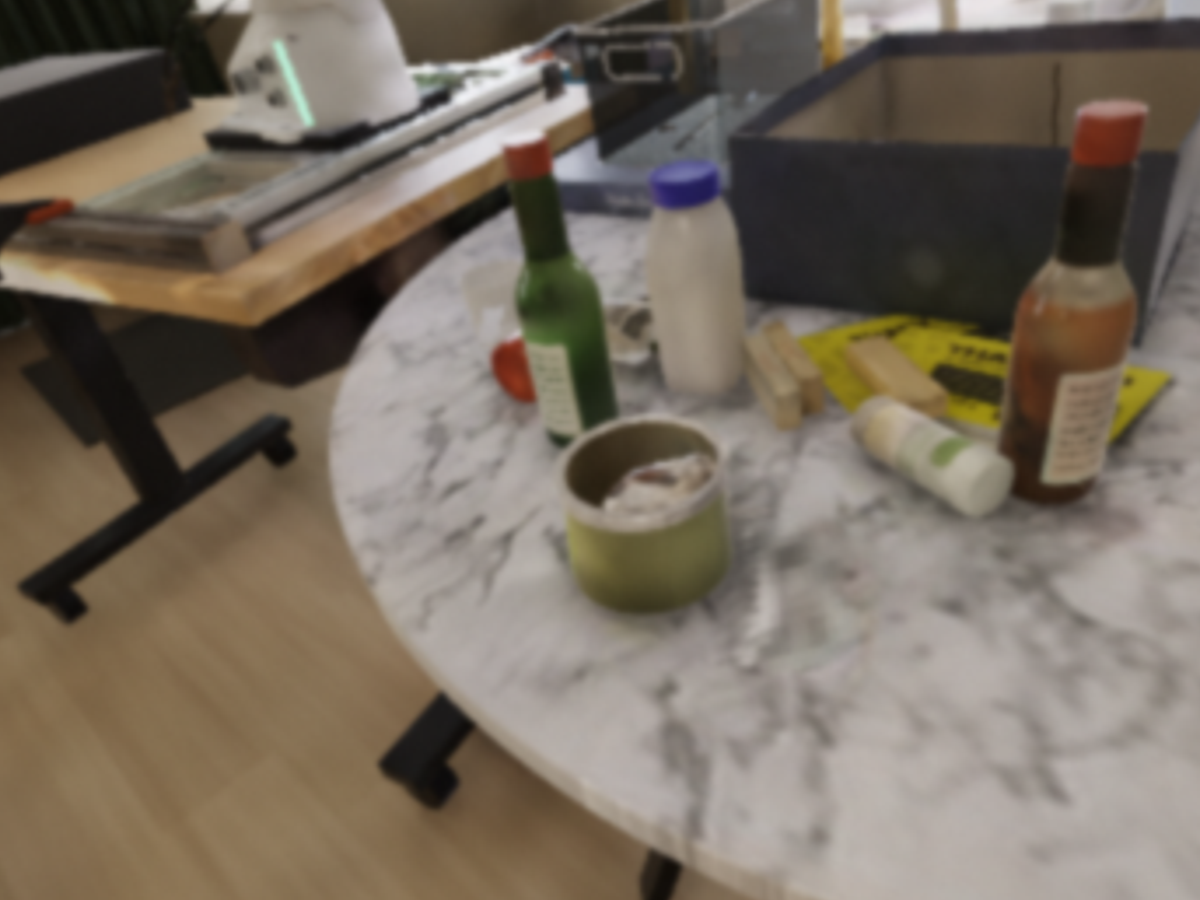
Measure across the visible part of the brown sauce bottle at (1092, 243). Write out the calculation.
True size ≈ 17.8 cm
Edges: (1033, 504), (1125, 102)
Apparent size = √((1125 - 1033)² + (504 - 102)²) = 412 px
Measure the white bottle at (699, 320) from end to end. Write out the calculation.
True size ≈ 11.5 cm
Edges: (685, 207), (709, 394)
Apparent size = √((709 - 685)² + (394 - 207)²) = 189 px
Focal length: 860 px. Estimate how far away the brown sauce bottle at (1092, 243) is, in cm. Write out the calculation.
Depth = focal length · true size / apparent size = 860 · 17.8 / 412 = 37.2 cm
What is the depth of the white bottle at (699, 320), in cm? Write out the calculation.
Depth = focal length · true size / apparent size = 860 · 11.5 / 189 = 52.3 cm
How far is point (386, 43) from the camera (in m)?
0.846
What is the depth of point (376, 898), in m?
1.122
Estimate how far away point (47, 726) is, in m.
1.457
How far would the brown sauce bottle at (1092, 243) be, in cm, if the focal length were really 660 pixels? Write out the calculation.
Depth = focal length · true size / apparent size = 660 · 17.8 / 412 = 28.5 cm
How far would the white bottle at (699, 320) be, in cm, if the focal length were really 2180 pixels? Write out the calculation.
Depth = focal length · true size / apparent size = 2180 · 11.5 / 189 = 132.6 cm
